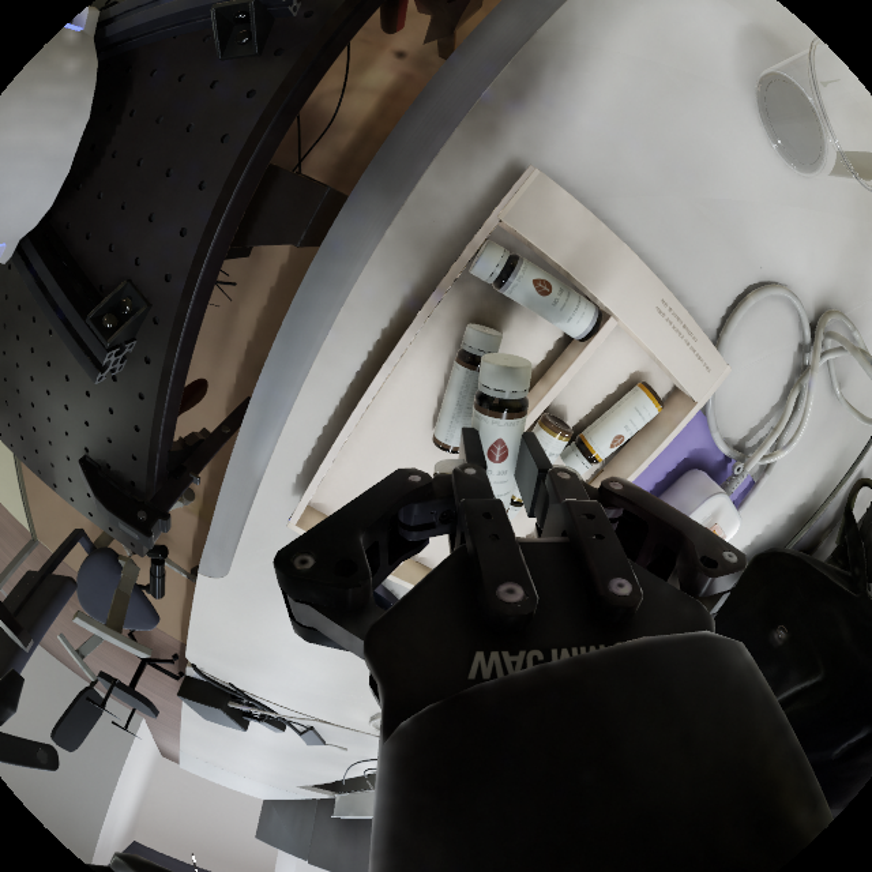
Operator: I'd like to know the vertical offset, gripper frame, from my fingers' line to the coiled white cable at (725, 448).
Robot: 4 centimeters down
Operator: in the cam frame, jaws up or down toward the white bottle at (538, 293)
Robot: up
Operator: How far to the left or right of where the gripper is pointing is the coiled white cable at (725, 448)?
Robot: 21 centimeters to the right
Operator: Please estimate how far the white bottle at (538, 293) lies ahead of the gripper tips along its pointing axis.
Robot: about 5 centimeters
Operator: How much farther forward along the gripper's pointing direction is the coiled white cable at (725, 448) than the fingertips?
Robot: about 7 centimeters
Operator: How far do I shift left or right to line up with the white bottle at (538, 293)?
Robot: 3 centimeters to the right
